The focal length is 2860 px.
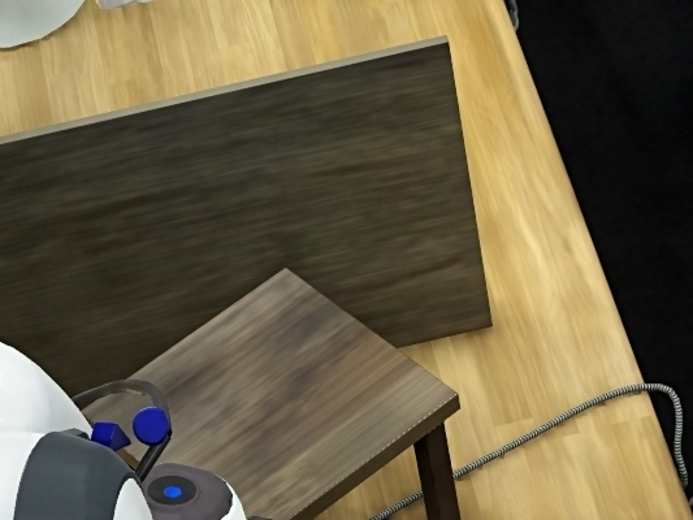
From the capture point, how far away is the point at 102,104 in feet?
8.45

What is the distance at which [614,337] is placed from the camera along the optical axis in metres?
2.28

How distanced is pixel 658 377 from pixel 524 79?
2.576ft

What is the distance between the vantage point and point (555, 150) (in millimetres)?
2449

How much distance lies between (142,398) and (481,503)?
0.28 meters

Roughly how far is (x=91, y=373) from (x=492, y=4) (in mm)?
572

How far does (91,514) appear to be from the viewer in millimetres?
1188

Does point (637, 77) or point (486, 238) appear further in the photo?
point (637, 77)

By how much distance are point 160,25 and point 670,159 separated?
100.9cm

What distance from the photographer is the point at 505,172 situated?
2438 mm

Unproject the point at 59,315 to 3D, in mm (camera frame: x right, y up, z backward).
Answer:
(-223, -43, -2221)

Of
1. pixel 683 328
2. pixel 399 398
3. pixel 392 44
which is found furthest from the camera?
pixel 683 328

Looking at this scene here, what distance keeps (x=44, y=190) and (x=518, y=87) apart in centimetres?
53.9

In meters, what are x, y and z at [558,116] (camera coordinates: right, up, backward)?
(0.263, 0.179, -3.557)

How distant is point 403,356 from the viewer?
82.54 inches

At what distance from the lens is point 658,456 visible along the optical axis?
2188 millimetres

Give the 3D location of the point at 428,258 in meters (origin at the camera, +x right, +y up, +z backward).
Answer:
(0.064, 0.002, -2.250)

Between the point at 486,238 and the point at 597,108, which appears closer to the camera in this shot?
the point at 486,238

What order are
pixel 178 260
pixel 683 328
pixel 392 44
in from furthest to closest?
pixel 683 328, pixel 392 44, pixel 178 260

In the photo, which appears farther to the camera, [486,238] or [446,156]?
[486,238]

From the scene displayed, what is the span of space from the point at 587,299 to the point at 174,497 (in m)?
0.77

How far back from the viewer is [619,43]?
3.64 m

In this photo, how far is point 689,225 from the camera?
3388 millimetres
